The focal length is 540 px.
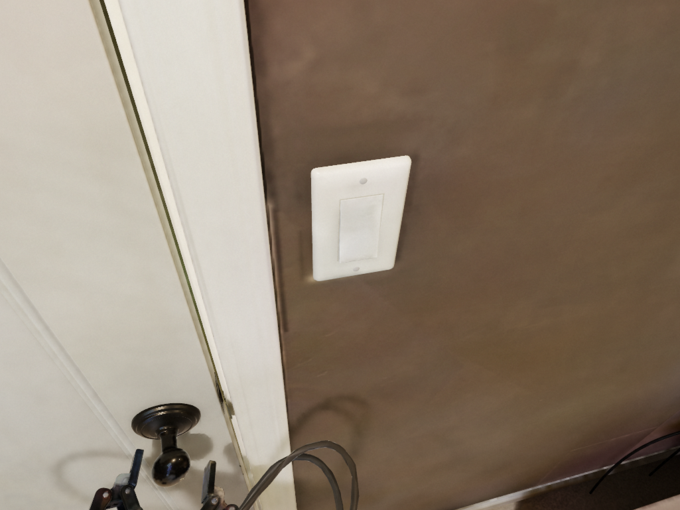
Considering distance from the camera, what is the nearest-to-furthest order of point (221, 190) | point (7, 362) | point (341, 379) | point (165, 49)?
point (165, 49), point (221, 190), point (7, 362), point (341, 379)

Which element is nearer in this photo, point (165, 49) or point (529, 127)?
point (165, 49)

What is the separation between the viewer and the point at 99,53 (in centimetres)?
27.3

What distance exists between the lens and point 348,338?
53.7 centimetres

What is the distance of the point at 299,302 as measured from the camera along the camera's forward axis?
46.8cm

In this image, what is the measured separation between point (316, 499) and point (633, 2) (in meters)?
0.865

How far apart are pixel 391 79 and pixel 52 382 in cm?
39.9

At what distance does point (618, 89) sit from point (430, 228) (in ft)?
0.544

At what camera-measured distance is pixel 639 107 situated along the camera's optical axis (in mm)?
390

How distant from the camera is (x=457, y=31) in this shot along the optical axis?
1.009 ft

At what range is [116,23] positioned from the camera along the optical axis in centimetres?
26.5

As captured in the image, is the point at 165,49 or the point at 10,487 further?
the point at 10,487

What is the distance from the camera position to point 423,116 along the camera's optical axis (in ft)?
1.141

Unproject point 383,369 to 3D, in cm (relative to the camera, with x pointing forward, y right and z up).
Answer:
(60.8, 5.0, -13.1)

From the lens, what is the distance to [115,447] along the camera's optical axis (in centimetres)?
61.4

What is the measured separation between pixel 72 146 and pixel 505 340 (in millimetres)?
504

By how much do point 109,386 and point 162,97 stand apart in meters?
0.313

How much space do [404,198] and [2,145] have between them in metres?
0.248

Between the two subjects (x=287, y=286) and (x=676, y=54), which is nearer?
(x=676, y=54)

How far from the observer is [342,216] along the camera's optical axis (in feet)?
1.275

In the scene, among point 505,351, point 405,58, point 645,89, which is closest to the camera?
point 405,58

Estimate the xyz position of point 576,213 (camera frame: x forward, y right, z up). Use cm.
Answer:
(47.2, 21.1, 3.7)

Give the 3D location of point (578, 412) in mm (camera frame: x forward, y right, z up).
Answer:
(936, 427, -281)
